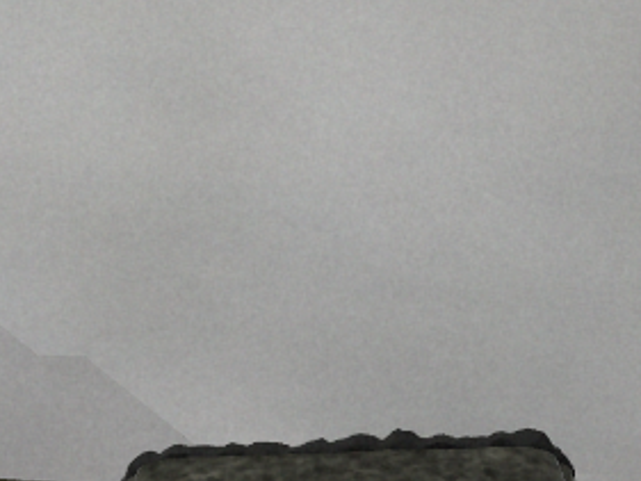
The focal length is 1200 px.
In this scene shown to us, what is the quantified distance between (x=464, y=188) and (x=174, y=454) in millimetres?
321

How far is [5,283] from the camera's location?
53.5 centimetres

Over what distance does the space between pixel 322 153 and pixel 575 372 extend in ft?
0.421

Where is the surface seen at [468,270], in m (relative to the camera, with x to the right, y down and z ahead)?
(0.056, 0.011, 0.454)

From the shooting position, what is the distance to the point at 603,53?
401 millimetres

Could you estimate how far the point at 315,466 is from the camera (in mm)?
127

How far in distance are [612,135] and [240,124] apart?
0.140 m

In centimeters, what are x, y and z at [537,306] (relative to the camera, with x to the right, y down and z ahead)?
(8.2, 2.5, 45.2)

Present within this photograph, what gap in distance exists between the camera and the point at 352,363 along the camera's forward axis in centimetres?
49.2

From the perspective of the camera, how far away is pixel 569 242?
1.429ft

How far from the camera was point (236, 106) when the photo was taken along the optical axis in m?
0.456

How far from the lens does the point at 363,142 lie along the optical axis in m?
0.445

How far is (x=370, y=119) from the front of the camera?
0.440 m

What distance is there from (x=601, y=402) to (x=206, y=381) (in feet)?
0.555

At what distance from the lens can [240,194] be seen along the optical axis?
1.553 feet

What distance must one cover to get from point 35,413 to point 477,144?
262 millimetres

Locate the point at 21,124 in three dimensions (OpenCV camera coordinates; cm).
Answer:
(-12.4, -4.8, 49.3)
